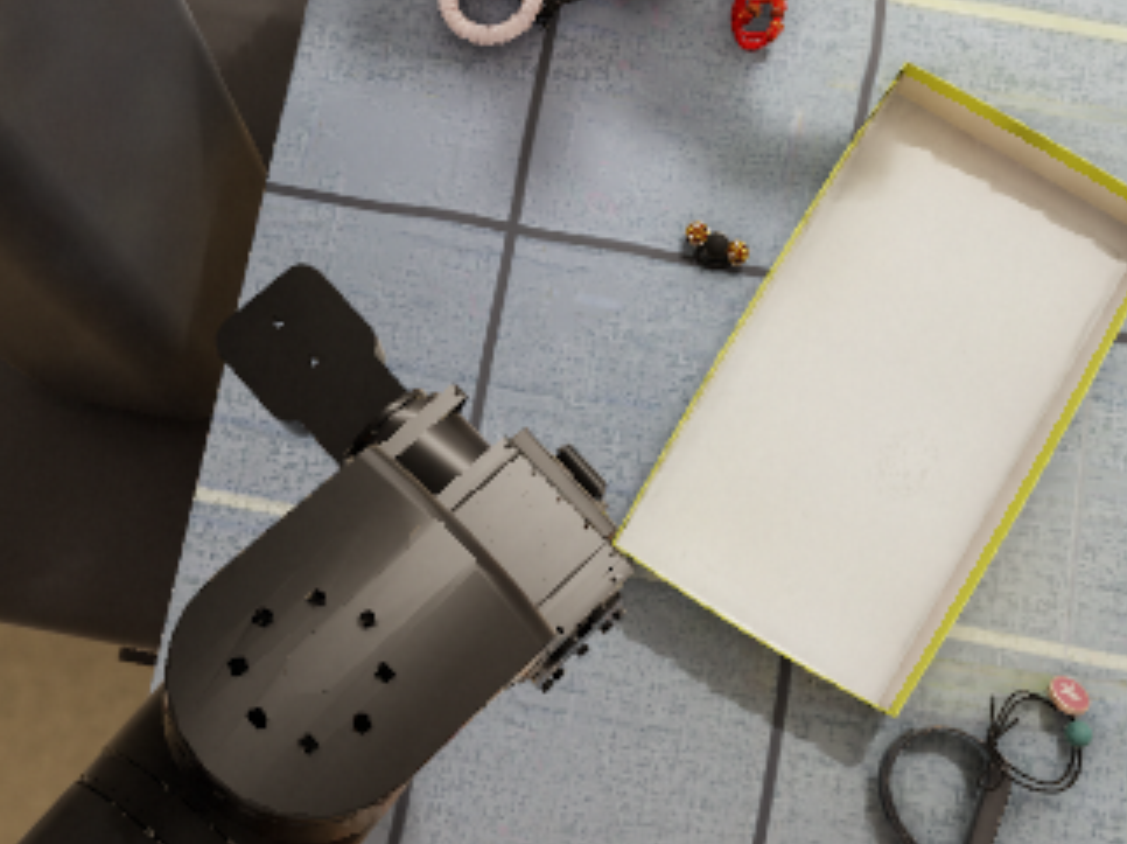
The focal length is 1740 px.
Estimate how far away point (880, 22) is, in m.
0.917
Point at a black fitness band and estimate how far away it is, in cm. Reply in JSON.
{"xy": [988, 828], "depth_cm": 80.9}
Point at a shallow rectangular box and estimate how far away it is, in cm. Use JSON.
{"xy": [897, 379], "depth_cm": 87.4}
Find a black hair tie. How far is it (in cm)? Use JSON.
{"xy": [1079, 702], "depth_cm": 82.9}
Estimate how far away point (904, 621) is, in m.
0.847
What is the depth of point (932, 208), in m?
0.894
